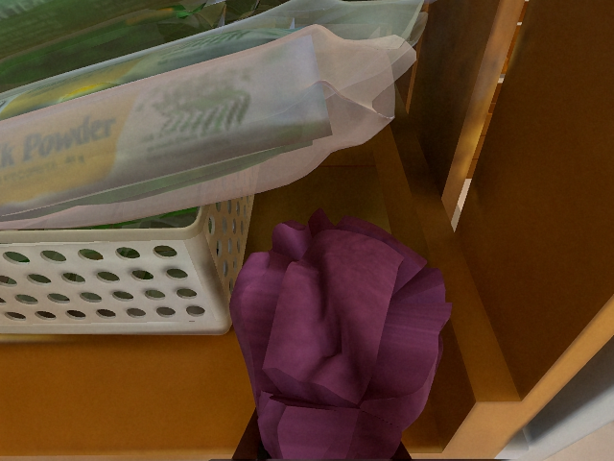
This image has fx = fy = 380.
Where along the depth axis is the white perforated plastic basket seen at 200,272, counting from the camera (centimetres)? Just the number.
17.9

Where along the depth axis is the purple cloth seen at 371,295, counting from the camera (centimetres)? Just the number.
12.1

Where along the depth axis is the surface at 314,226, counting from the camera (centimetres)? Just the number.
16.2

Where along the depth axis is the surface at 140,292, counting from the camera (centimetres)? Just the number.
19.2

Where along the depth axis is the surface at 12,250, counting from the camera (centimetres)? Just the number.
16.3

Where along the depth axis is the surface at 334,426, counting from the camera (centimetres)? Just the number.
11.1

